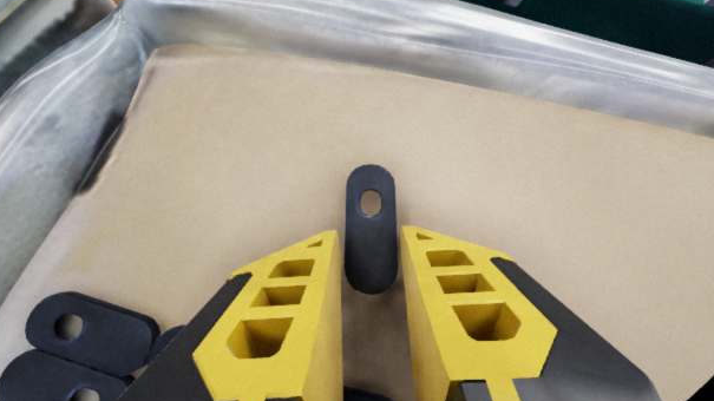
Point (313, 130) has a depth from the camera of 13 cm.
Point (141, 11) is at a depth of 12 cm.
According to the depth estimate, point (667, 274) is 12 cm from the camera.
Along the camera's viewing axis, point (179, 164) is 13 cm out.
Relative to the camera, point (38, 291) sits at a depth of 12 cm.
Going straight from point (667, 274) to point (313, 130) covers 17 cm.
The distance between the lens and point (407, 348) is 11 cm.
